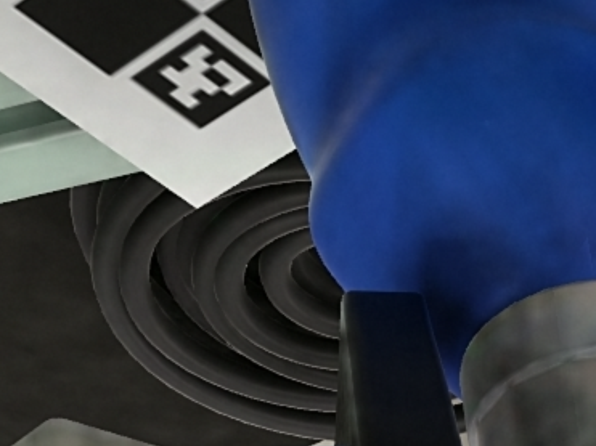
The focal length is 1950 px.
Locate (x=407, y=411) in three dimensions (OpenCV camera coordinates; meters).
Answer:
(0.008, 0.014, 0.144)

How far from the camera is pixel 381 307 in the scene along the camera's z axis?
6.46 inches

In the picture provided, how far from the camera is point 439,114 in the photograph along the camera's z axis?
0.171 meters

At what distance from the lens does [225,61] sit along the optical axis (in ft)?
0.974

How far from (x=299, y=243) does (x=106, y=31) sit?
109mm

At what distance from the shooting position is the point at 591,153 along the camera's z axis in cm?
16.9

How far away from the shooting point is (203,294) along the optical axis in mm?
409

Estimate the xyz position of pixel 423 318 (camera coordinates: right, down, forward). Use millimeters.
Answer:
(10, 8, 162)

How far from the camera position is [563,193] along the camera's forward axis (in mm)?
168

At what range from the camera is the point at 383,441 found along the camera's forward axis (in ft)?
0.457

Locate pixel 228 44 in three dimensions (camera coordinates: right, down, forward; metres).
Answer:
(-0.010, -0.027, 0.294)

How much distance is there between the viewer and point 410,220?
17.5 cm

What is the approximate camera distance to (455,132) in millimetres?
170
